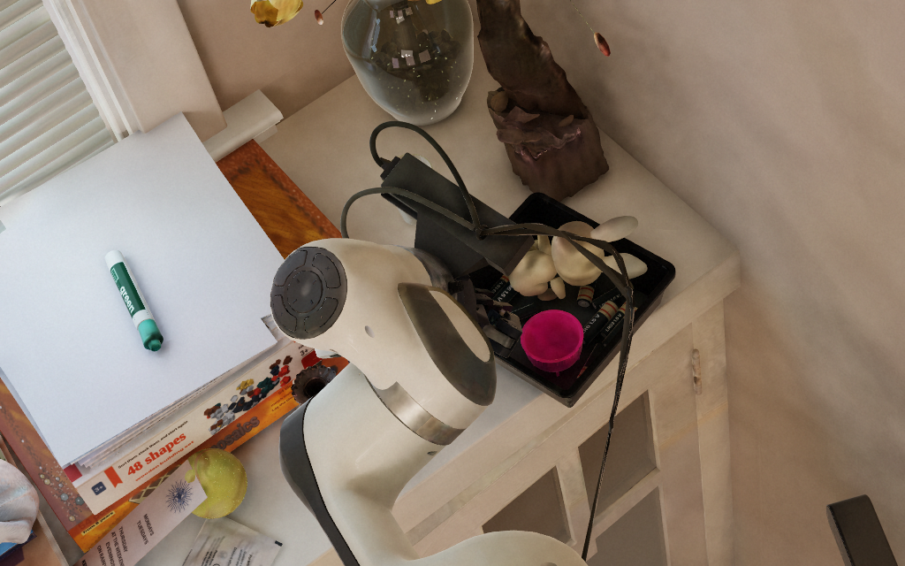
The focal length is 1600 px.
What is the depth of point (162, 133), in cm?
158.7
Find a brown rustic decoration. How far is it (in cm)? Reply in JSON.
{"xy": [544, 152], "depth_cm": 156.3}
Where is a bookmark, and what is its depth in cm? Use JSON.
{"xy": [124, 543], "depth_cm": 144.2}
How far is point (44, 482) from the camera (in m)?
1.464
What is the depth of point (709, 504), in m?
1.975
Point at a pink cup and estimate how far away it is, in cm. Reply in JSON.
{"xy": [558, 339], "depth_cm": 151.5}
